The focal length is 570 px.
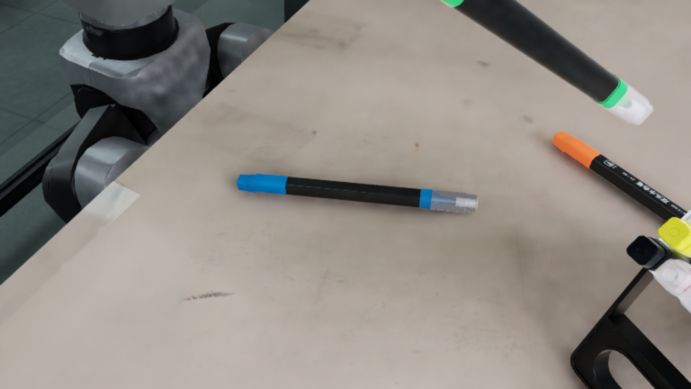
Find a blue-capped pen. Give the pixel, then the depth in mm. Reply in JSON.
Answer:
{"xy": [310, 188], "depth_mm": 363}

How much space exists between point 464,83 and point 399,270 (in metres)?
0.197

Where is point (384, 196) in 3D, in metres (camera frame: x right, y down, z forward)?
(0.024, 0.001, 0.357)

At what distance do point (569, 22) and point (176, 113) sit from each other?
1.314ft

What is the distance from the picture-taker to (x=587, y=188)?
1.227 ft

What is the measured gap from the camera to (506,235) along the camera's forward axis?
0.347 meters

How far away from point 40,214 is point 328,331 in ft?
4.477

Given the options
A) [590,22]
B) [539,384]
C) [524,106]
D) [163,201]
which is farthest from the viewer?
[590,22]

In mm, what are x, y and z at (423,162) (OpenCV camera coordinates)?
(53, -22, 394)

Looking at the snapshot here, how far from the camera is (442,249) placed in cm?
34.0

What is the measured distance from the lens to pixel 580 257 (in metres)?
0.334

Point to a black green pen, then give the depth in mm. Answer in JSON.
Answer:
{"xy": [604, 87], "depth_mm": 188}

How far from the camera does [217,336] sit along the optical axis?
0.301 metres

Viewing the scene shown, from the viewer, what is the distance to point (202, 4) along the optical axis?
7.275 ft

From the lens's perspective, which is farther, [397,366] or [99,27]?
[99,27]

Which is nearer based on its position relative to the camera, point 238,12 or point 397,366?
point 397,366

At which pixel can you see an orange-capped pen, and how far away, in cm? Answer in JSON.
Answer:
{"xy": [651, 197], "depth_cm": 35.1}

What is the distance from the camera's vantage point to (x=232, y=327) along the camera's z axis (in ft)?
0.998

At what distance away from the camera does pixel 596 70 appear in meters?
0.179

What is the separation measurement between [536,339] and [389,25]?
33.0 centimetres
